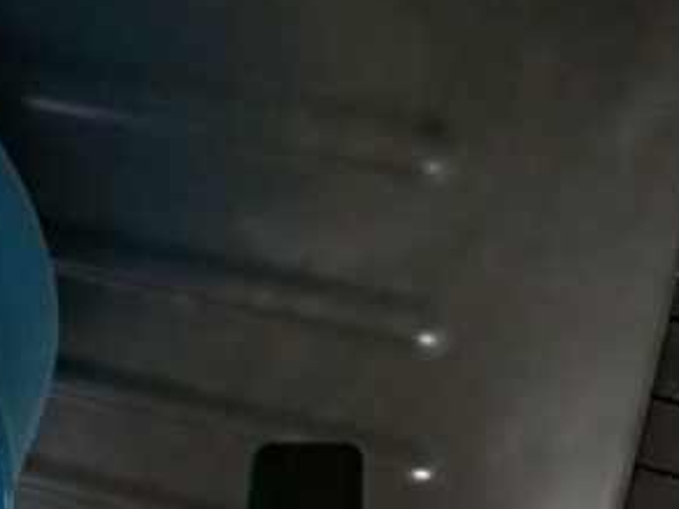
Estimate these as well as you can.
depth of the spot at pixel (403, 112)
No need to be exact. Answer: 14 centimetres.
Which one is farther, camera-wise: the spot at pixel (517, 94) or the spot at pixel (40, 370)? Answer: I think the spot at pixel (40, 370).
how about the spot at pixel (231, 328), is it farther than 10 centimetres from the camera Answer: Yes
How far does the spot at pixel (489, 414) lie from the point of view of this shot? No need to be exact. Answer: Approximately 16 centimetres.
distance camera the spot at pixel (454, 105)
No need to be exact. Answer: Somewhere near 13 centimetres.
